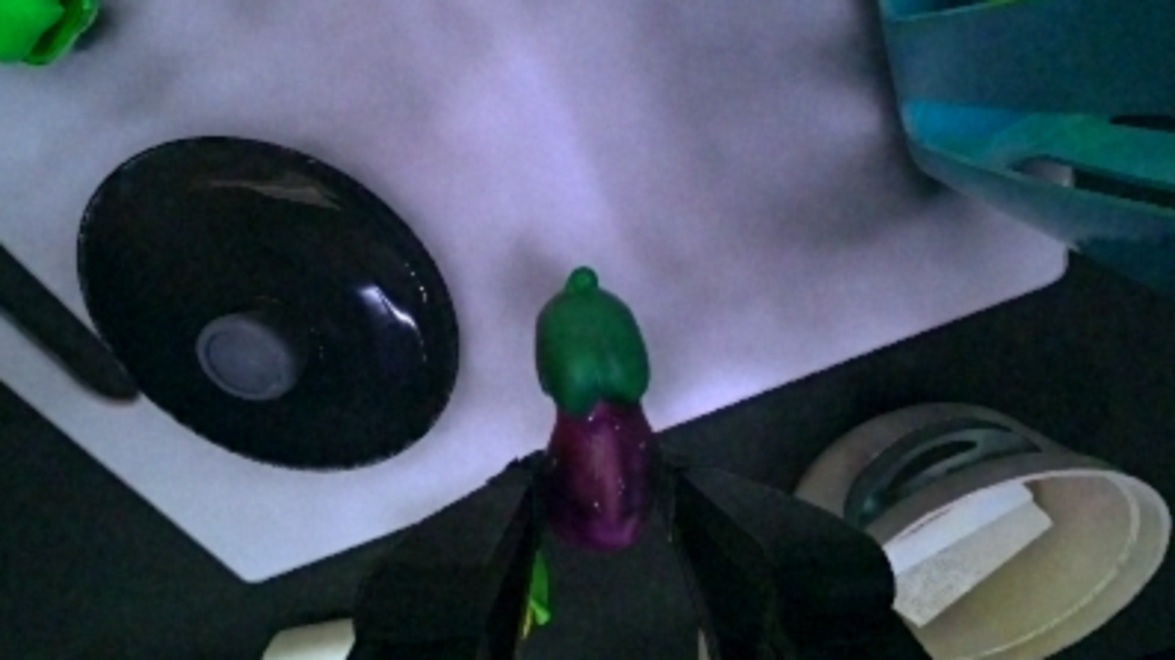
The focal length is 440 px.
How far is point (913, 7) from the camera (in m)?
0.119
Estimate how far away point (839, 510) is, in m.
0.170
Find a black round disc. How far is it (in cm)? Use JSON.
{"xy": [309, 332], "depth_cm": 14.2}
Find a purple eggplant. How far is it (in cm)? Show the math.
Position in the image: (620, 501)
Edge pixels: (591, 269), (604, 550)
Span in pixels = √((604 − 591)² + (550 − 269)²) = 281 px
True span ≈ 7.6 cm
Distance from the camera = focal length × true span ÷ span in pixels = 440 × 7.6 ÷ 281 = 11.9 cm
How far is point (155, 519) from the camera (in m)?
0.197
